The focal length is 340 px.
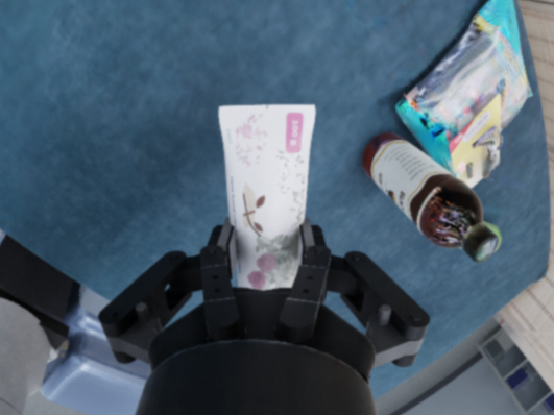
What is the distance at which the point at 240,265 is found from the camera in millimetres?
201

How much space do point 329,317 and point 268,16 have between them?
27.8 cm

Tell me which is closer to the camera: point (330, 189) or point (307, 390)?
point (307, 390)

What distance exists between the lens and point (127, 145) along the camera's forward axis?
1.054 ft

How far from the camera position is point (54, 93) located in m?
0.270

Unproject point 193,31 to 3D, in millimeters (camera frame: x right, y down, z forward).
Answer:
(-77, -162, 279)

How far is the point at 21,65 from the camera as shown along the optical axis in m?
0.244

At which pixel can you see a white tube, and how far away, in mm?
[284, 148], 181 mm

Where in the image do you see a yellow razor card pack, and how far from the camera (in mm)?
(481,153), 404 mm

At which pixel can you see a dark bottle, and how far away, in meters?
[428, 203], 0.285 meters

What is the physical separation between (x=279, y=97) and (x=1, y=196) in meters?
0.338

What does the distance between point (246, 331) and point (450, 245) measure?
23.4 cm

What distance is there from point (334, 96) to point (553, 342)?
898mm

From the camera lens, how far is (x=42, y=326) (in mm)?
393

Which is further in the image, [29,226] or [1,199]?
[29,226]

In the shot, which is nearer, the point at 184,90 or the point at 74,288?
the point at 184,90

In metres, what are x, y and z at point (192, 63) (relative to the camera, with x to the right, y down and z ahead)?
(-0.080, -0.137, 0.295)

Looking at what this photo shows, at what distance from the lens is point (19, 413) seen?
0.286 metres

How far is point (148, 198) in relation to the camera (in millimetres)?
360

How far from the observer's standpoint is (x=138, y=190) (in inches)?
13.81
